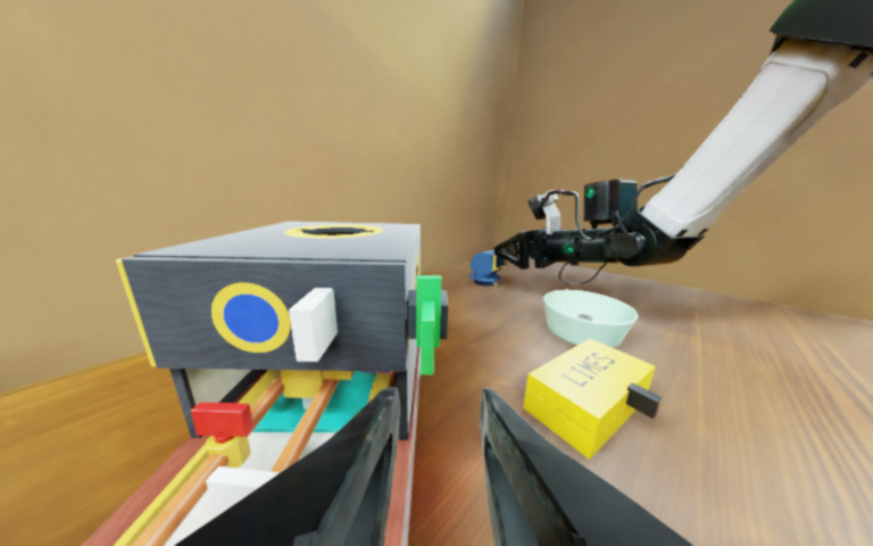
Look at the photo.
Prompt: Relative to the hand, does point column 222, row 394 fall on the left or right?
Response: left

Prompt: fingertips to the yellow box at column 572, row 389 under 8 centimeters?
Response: no

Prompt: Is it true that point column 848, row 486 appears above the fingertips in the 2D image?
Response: no

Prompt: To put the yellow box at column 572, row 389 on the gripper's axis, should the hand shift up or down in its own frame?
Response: down

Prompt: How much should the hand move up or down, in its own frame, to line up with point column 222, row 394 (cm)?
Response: down: 6.4

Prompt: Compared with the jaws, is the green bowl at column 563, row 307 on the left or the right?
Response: right

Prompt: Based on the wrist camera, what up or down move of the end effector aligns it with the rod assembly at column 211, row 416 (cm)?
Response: down: 3.1

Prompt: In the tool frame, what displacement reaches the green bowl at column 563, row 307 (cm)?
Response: right: 21.0, then down: 11.1, then forward: 34.2

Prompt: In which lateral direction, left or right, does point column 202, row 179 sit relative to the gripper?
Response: left

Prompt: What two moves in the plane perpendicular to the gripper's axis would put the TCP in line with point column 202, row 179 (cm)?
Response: left: 30.0, then up: 8.8

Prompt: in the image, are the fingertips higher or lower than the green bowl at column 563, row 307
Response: lower

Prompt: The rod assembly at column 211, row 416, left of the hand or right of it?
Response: left

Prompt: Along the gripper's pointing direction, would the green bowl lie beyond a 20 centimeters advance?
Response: yes

